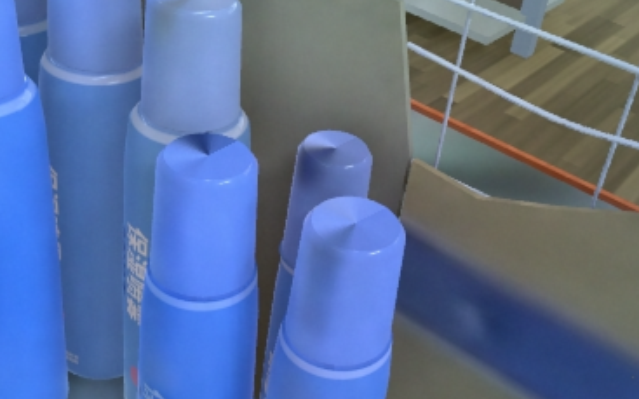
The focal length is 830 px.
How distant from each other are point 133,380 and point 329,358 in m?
0.146

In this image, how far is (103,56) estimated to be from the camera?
33.8cm

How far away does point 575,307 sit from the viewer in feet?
0.934

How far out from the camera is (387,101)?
0.306 meters

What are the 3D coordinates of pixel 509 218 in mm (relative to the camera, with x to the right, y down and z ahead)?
(67, 7, 289)

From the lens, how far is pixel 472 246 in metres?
0.303

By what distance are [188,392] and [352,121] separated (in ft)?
0.389

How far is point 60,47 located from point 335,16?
0.112 m

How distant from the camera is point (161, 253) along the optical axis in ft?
0.958

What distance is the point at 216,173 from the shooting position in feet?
0.904

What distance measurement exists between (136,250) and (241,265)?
6.7 centimetres

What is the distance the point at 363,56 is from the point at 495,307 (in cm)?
10.6

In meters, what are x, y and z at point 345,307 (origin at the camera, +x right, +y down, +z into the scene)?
(0.009, 0.034, 0.265)

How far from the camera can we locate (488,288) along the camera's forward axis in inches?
12.05

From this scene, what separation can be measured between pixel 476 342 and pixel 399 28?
4.87 inches

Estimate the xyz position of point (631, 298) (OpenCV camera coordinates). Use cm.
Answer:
(10.4, 3.3, 27.0)

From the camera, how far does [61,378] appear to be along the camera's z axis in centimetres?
40.2

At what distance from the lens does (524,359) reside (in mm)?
308
